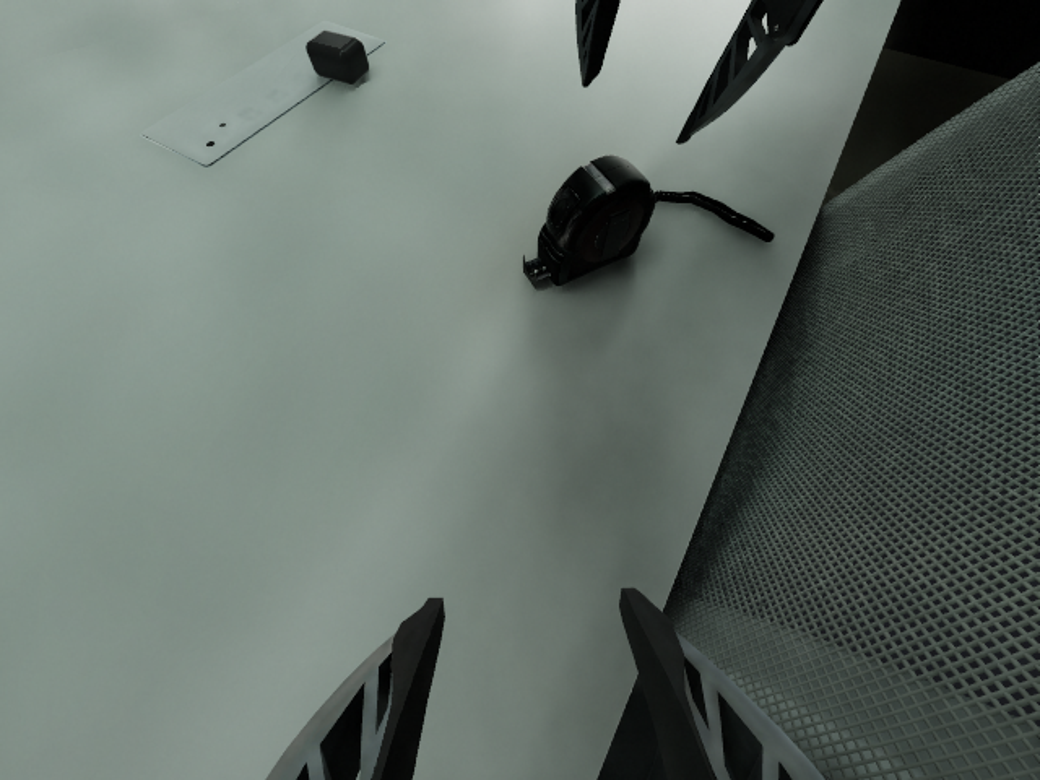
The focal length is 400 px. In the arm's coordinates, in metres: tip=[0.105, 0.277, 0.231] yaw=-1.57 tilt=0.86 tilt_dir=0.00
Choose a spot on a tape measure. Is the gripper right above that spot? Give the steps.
Tape measure: pixel (603, 226)
Where the gripper would land: (527, 600)
Error right in the image ≈ 0.061 m
Error up in the image ≈ 0.256 m
Image right, in the arm's axes = (cos(yaw), sin(yaw)) = (cos(-1.57), sin(-1.57)) = (0.001, -1.000)
Image up, in the arm's axes = (-sin(yaw), cos(yaw)) = (1.000, 0.001)
Move = error right · image right + error up · image up = 0.061 · (0.001, -1.000) + 0.256 · (1.000, 0.001) = (0.256, -0.061) m
New position = tip + move = (0.105, 0.277) + (0.256, -0.061) = (0.361, 0.216) m
Distance to move = √(0.256² + (-0.061)²) = 0.263 m
Lined up (within 0.02 m)? 0.263 ≥ 0.02, so no
